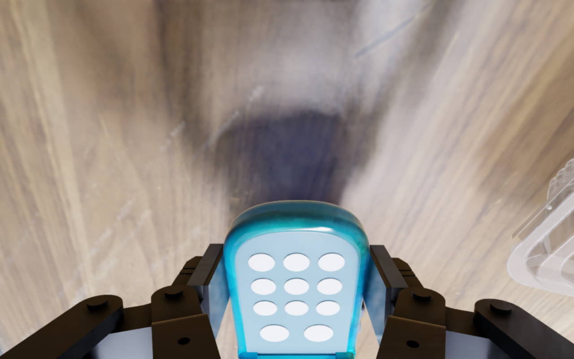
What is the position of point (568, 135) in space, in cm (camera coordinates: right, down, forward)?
(11.1, -1.7, 15.7)

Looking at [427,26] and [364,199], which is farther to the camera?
[364,199]

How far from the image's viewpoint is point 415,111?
15.2cm

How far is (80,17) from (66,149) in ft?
0.19

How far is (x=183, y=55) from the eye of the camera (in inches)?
5.52

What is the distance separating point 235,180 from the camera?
17.6 cm

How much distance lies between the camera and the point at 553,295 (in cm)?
22.3

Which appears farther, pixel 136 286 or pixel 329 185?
pixel 136 286

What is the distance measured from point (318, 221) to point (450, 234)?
9.7cm

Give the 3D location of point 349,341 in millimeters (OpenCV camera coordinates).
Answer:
(26, 68, 168)

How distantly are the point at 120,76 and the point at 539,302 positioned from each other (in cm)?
24.5

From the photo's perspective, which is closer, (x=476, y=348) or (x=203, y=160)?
(x=476, y=348)

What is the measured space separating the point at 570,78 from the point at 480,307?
94 mm

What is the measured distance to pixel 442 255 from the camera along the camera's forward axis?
8.04 inches

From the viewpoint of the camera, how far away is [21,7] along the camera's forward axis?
13.1 centimetres

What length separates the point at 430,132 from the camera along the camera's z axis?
0.517ft

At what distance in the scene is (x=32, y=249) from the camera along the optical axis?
0.21 m
